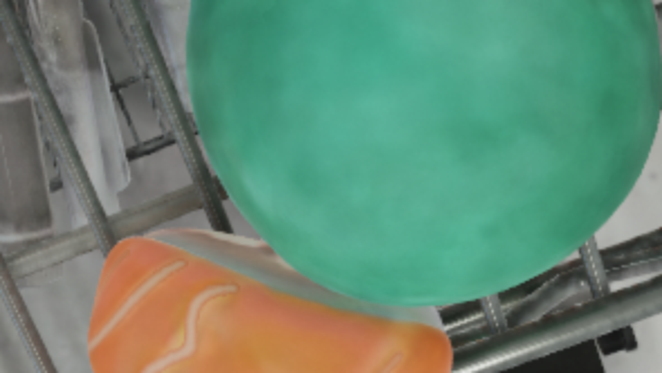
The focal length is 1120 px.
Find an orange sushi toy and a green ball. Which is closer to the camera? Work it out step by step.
Orange sushi toy: pixel (187, 320), depth ≈ 17.5 cm
Green ball: pixel (353, 151), depth ≈ 13.6 cm
Compare the depths: 13.6 < 17.5
Answer: green ball
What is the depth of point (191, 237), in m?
0.19
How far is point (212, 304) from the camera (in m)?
0.17
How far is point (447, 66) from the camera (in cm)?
13.1
